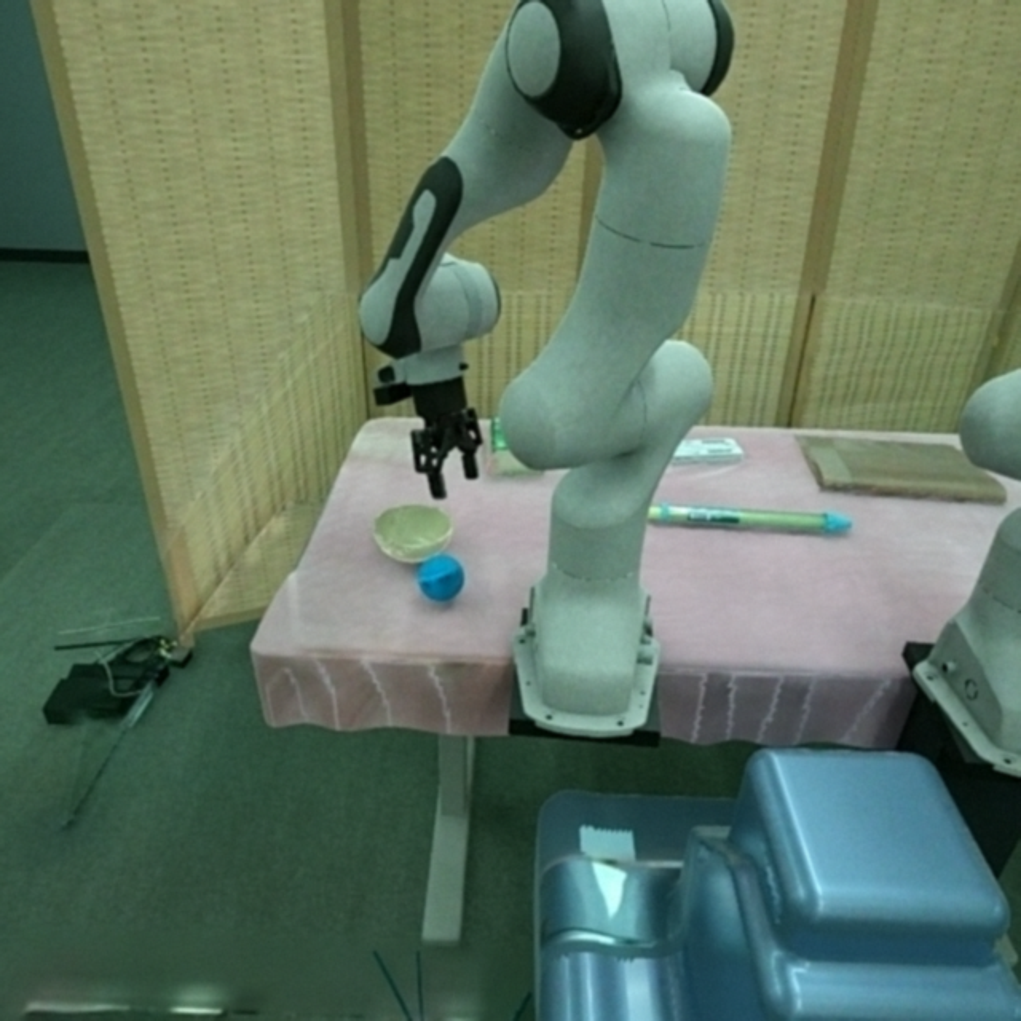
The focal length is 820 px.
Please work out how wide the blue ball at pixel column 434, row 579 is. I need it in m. around 0.06 m
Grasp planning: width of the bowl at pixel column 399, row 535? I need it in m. around 0.11 m
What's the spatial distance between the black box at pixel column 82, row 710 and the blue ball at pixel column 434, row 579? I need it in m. around 1.23 m
